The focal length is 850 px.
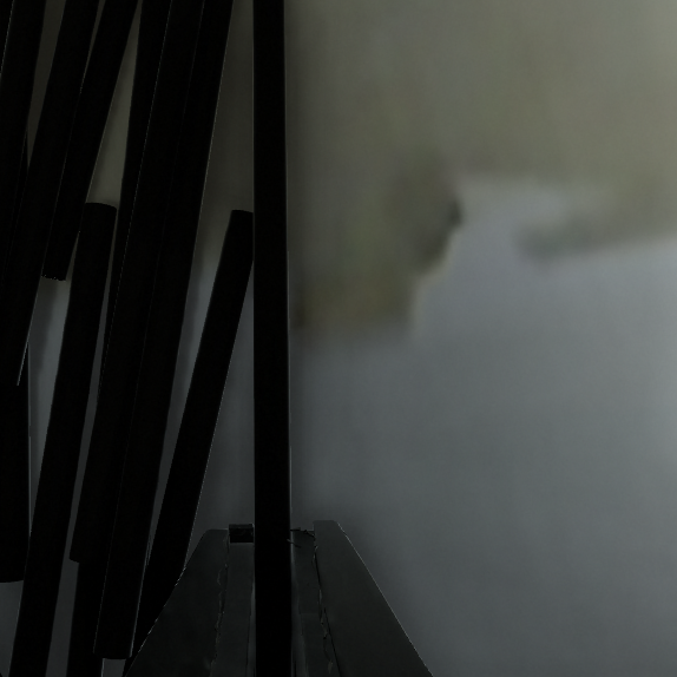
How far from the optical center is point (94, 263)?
104 mm

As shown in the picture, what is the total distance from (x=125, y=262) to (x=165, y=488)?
27 mm

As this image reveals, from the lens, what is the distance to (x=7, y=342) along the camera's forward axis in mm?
99

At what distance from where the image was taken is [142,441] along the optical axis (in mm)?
99

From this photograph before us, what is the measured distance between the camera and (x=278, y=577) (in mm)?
97

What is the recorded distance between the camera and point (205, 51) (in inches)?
4.11

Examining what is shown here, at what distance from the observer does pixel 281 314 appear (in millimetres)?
101

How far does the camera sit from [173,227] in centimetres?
10.2

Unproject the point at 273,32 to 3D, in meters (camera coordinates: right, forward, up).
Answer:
(-0.008, 0.104, 0.039)

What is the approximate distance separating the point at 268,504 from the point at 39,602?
29 millimetres

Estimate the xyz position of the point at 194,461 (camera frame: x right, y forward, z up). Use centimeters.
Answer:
(-1.7, 10.2, -1.4)

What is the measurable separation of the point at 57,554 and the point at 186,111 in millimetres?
56

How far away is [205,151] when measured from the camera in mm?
104

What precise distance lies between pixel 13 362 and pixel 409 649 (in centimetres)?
5.8

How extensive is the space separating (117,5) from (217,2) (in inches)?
0.54

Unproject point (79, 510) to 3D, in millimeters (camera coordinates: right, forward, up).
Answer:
(-30, 99, -20)

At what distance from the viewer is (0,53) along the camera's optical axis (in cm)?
10.6

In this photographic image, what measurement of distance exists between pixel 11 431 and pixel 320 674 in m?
0.056
